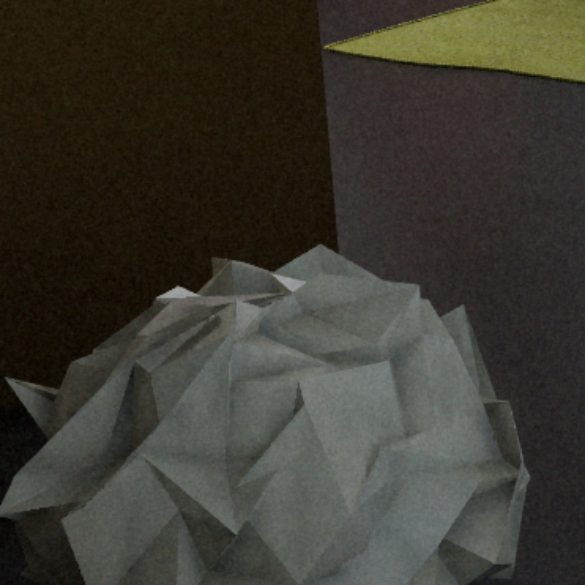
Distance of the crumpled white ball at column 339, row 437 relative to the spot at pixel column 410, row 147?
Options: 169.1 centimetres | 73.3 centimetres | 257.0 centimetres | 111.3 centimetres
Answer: 73.3 centimetres
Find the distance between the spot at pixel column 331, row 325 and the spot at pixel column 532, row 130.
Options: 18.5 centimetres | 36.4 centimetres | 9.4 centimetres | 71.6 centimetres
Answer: 71.6 centimetres
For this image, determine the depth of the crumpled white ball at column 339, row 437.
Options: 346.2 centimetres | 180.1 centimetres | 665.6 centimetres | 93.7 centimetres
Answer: 93.7 centimetres
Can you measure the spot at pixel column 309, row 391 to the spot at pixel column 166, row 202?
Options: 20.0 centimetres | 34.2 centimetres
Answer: 34.2 centimetres
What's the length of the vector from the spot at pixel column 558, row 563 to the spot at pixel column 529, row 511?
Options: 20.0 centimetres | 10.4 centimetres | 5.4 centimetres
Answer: 5.4 centimetres
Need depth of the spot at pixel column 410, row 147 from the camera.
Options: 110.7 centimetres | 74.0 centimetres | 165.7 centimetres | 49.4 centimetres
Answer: 165.7 centimetres
